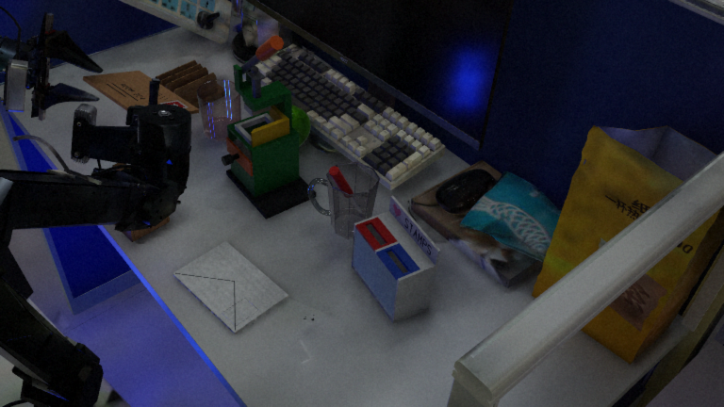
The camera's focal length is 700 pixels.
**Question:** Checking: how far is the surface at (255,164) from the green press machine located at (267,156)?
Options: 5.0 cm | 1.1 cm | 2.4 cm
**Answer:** 2.4 cm

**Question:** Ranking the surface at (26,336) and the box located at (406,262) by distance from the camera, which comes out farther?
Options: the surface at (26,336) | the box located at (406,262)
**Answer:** the box located at (406,262)

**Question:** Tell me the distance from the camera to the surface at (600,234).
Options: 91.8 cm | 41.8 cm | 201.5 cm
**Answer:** 91.8 cm

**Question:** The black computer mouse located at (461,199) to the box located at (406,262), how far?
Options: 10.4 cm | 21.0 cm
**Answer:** 21.0 cm

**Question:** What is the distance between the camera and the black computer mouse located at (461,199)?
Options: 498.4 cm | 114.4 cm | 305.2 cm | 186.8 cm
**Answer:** 114.4 cm

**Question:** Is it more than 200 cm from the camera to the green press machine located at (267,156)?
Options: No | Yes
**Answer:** No

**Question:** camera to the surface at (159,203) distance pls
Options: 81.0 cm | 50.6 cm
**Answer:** 81.0 cm

